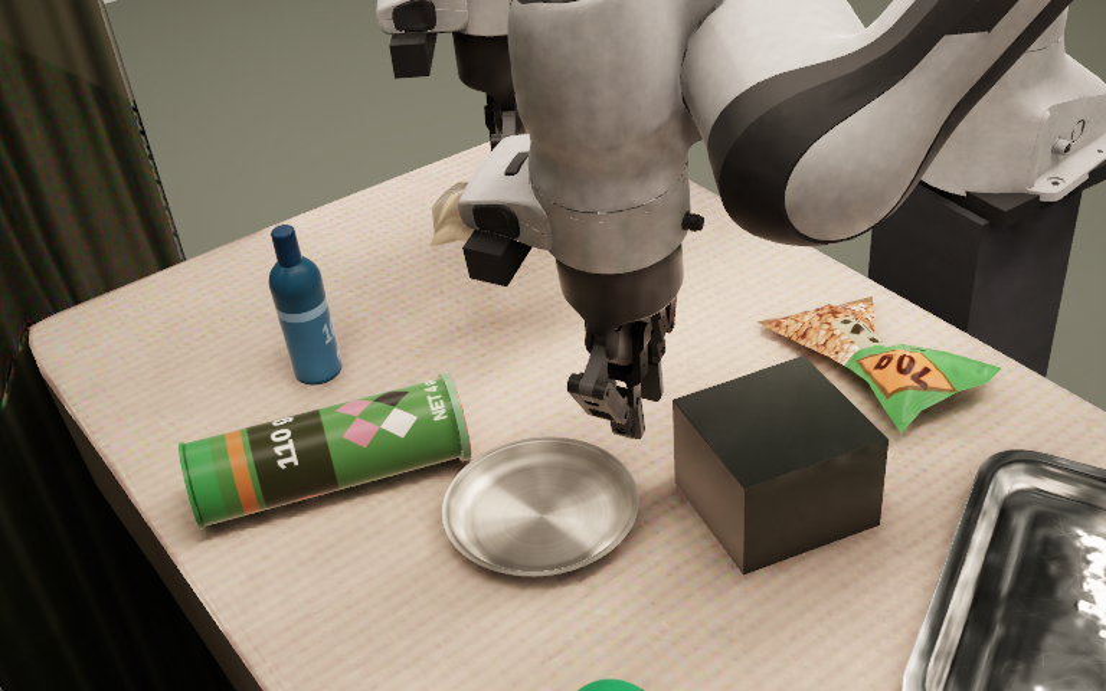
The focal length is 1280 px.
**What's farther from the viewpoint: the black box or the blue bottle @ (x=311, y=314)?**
blue bottle

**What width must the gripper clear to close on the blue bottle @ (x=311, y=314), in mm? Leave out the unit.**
42

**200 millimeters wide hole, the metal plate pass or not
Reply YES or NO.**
YES.

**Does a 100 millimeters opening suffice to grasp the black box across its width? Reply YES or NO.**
NO.

